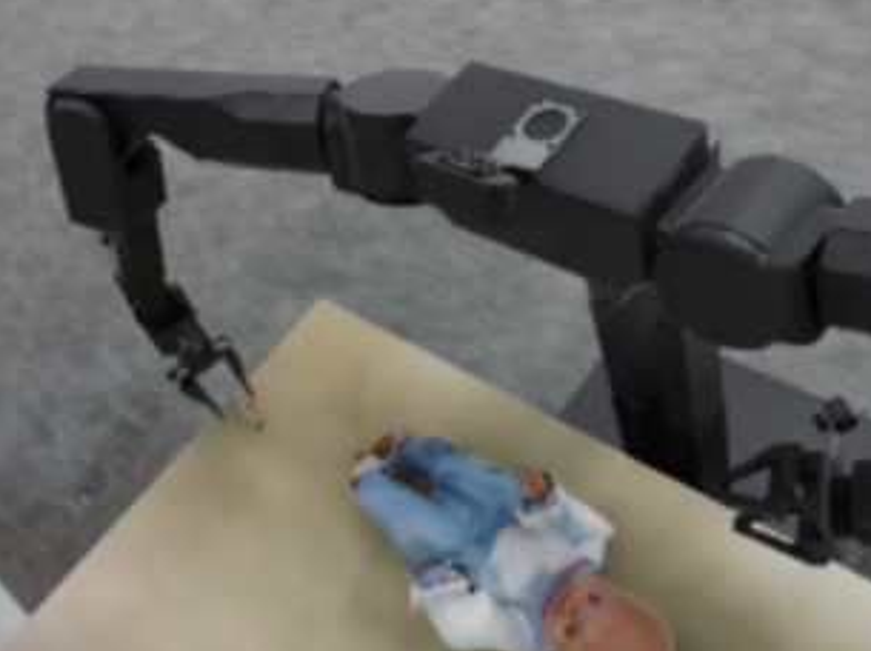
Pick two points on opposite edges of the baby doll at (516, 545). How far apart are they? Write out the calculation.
Physical size ≈ 21.0 cm
Opposite edges: (482, 650), (542, 468)
Size in pixels = √((542 − 482)² + (650 − 468)²) = 192 px
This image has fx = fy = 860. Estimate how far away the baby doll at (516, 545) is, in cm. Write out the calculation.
Distance from the camera = focal length × physical size ÷ size in pixels = 860 × 21.0 ÷ 192 = 94.1 cm
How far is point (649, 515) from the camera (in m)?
1.02
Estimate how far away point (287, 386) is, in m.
1.29
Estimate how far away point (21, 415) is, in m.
2.54
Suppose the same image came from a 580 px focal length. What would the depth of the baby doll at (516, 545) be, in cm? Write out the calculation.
Distance from the camera = focal length × physical size ÷ size in pixels = 580 × 21.0 ÷ 192 = 63.4 cm
